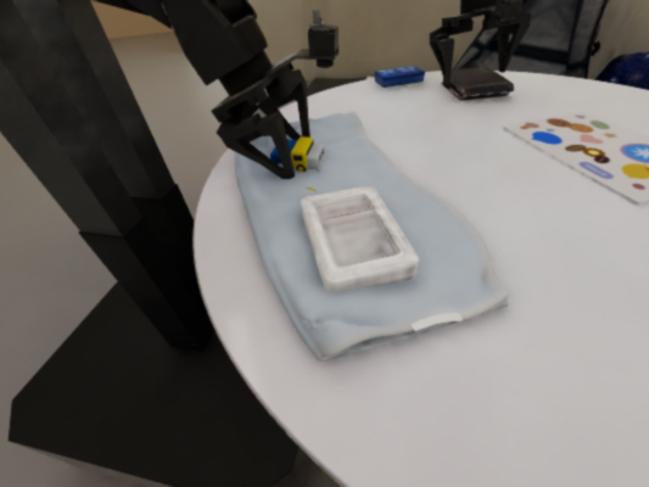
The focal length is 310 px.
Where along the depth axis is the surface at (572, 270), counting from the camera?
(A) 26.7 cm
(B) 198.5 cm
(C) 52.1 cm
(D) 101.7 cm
A
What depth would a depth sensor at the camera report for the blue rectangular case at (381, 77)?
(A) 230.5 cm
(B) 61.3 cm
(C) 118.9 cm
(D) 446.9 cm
B
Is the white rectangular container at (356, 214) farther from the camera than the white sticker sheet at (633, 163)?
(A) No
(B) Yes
A
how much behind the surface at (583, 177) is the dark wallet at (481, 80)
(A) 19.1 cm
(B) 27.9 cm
A
